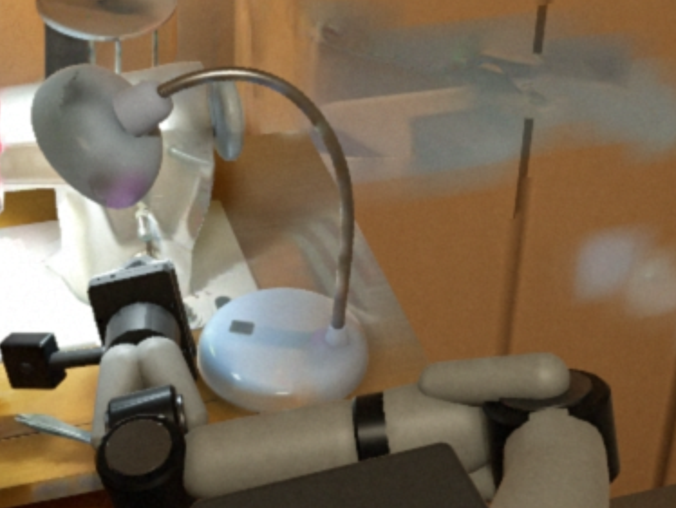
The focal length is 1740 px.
Q1. Estimate depth: the round shallow dish seen at <98, 11>. Give it in meters. Reply in plain English.
A1. Maybe 1.4 m.

Q2. Could you estimate how far the spot at <120, 122> is from the camera (meters)? Reply in plain English.
A2. Maybe 1.3 m.

Q3. Depth estimate for the spot at <313, 395>, please. Give it in meters. Reply in plain English.
A3. Approximately 1.4 m.

Q4. Quick one: depth of the spot at <492, 414> (meters)? Reply in plain English.
A4. 1.2 m from the camera.

